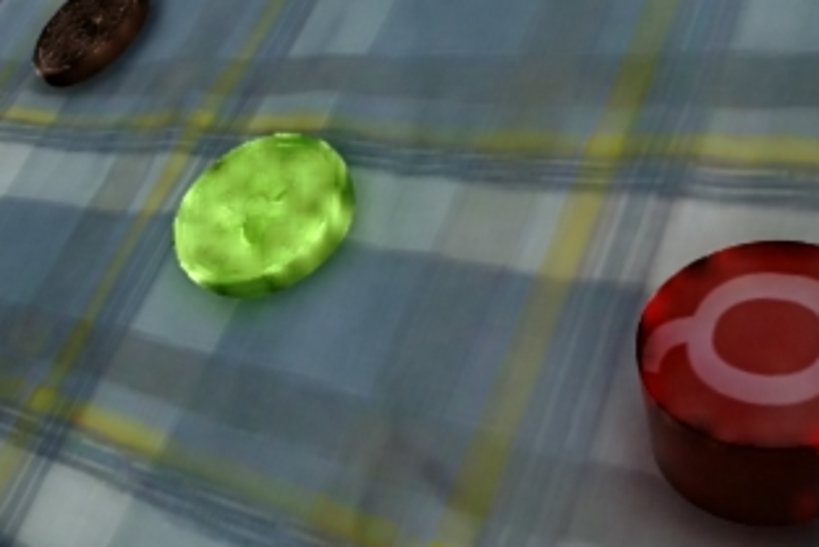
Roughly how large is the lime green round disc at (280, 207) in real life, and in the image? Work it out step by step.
Real size ~ 4.5 cm
Endpoints: (179, 258), (350, 173)
Apparent size = sqrt((350 - 179)**2 + (258 - 173)**2) = 191 px
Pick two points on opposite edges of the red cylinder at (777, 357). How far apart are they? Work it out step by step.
Real size ~ 3.8 cm
Endpoints: (777, 241), (777, 525)
Apparent size = 525 - 241 = 284 px
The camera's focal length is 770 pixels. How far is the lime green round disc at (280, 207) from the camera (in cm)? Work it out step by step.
Distance = focal length * real size / apparent size = 770 * 4.5 / 191 = 18.1 cm
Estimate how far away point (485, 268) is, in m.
0.151
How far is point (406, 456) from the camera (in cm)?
13.9
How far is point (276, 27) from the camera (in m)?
0.221
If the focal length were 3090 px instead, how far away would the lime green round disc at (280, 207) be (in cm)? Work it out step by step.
Distance = focal length * real size / apparent size = 3090 * 4.5 / 191 = 72.8 cm
